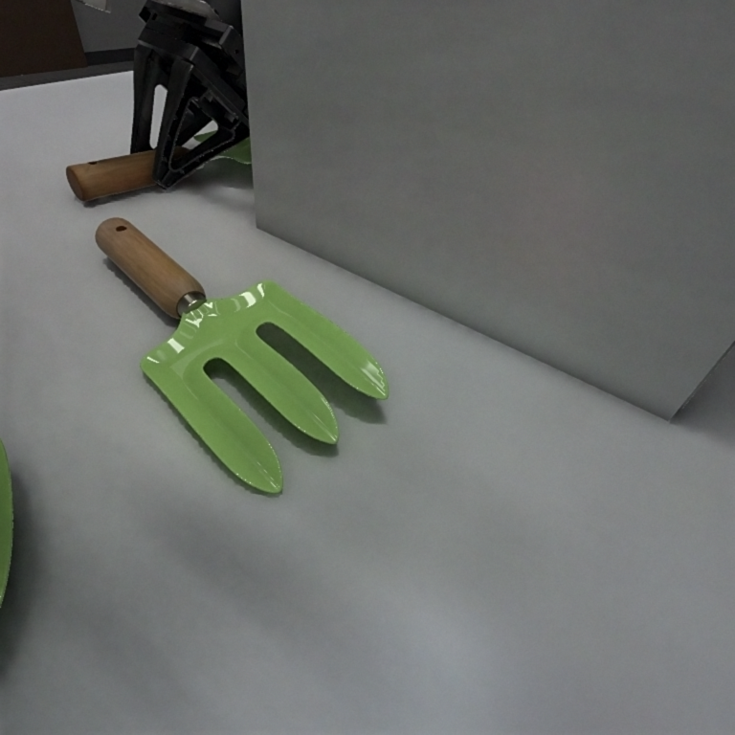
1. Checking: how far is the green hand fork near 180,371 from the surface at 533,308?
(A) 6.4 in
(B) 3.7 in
(A)
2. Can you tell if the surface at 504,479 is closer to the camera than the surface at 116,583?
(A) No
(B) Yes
(A)
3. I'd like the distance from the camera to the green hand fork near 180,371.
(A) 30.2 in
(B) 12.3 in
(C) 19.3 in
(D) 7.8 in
(D)
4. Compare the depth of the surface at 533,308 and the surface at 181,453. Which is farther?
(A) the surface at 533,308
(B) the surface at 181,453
(A)
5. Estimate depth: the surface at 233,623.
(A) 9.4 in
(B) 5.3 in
(B)
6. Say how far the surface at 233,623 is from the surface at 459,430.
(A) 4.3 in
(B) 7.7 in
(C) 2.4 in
(A)
